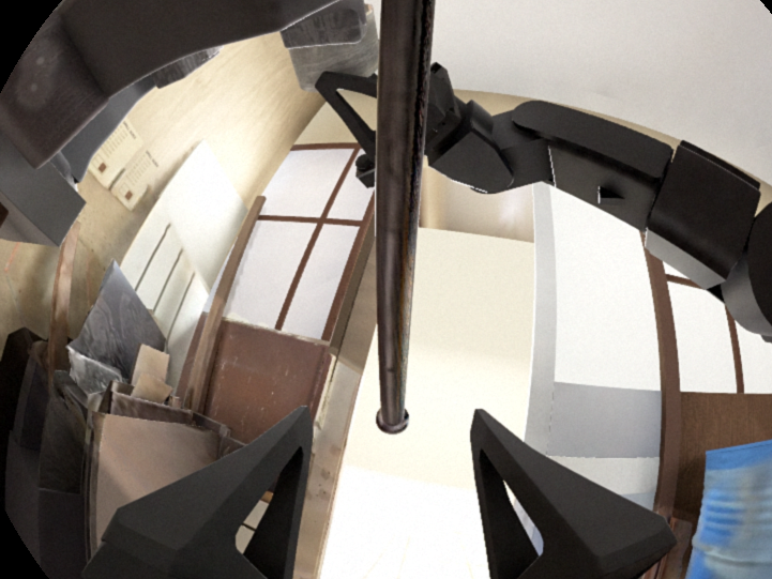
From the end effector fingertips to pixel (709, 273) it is 24.6 centimetres.
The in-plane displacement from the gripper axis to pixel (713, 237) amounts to 21.7 centimetres to the right and 6.5 centimetres up.
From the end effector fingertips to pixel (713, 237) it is 23.4 centimetres.
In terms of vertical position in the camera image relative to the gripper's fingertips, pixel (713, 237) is further up.
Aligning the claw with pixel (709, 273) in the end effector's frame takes 23.4 centimetres to the right and 3.6 centimetres up.
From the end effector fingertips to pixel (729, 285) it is 28.0 centimetres.
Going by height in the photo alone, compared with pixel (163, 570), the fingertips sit higher.
